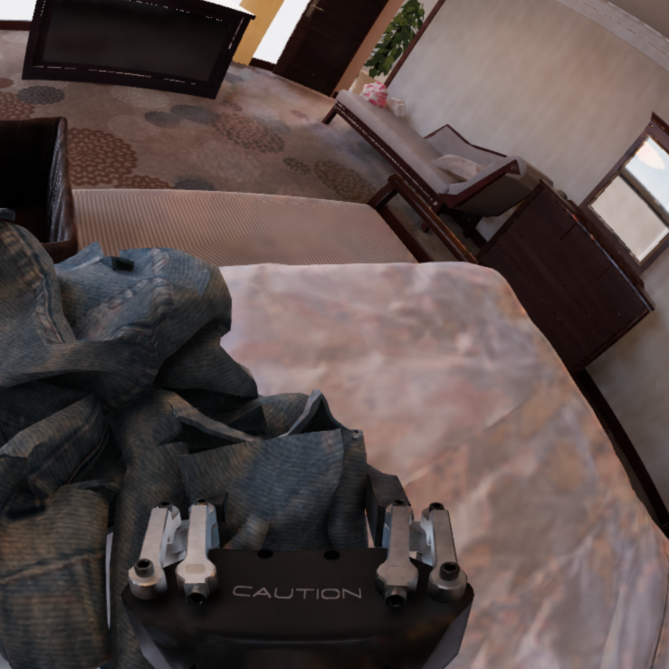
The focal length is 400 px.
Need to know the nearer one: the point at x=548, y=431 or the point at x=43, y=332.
The point at x=43, y=332
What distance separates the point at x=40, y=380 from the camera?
155 mm
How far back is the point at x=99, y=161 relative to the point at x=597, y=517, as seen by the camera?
757 mm
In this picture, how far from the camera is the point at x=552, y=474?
772 mm
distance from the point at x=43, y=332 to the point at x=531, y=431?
925 mm
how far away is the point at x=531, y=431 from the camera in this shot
826 mm
